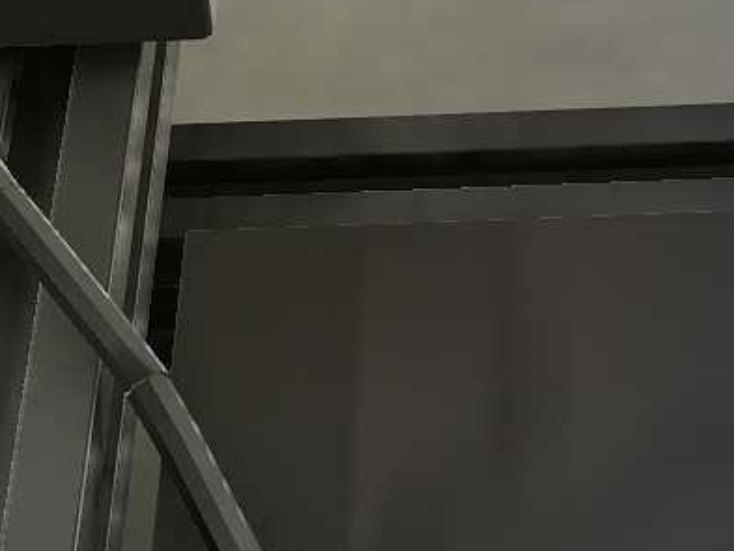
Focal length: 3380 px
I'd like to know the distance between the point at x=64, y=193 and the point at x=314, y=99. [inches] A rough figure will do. 50 inches
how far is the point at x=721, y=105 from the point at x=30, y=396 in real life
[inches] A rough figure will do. 6 inches
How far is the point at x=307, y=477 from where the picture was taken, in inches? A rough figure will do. 19 inches
